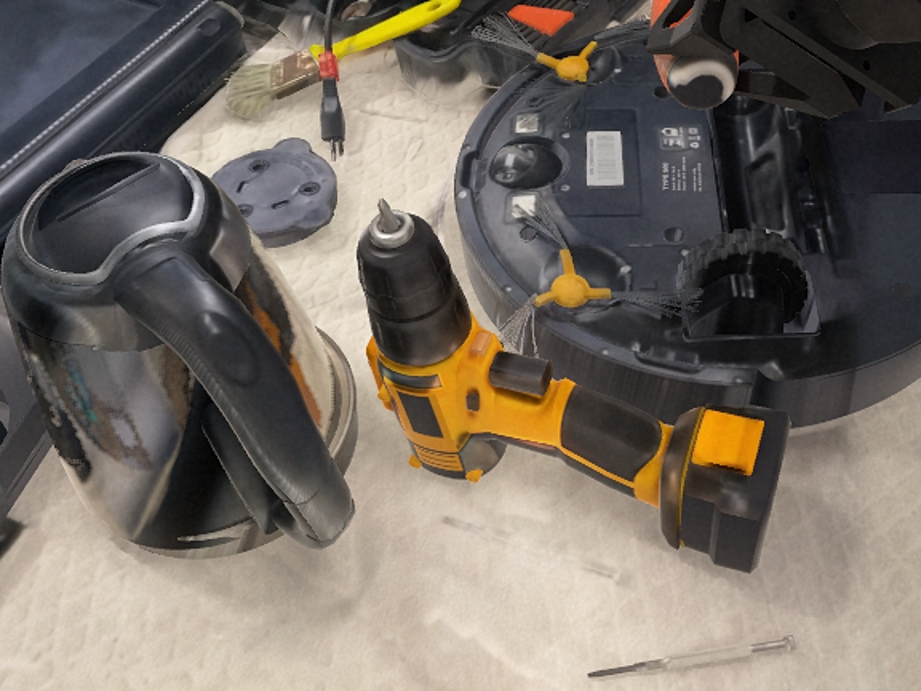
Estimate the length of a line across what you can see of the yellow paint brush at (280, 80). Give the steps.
Real size: about 7.9 cm
Edge pixels: (225, 97), (319, 70)
Size in pixels = sqrt((319 - 225)^2 + (97 - 70)^2) = 98 px
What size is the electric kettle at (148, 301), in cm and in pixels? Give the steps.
Real size: about 20.8 cm
Edge pixels: (78, 160), (269, 541)
Size in pixels = sqrt((269 - 78)^2 + (541 - 160)^2) = 426 px
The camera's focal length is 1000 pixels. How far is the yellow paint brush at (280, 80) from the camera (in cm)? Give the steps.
Distance = focal length * real size / size in pixels = 1000 * 7.9 / 98 = 80.6 cm
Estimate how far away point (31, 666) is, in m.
0.507
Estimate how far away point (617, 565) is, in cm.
52.3
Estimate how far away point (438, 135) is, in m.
0.754
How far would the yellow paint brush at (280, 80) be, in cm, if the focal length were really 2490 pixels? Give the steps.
Distance = focal length * real size / size in pixels = 2490 * 7.9 / 98 = 200.7 cm
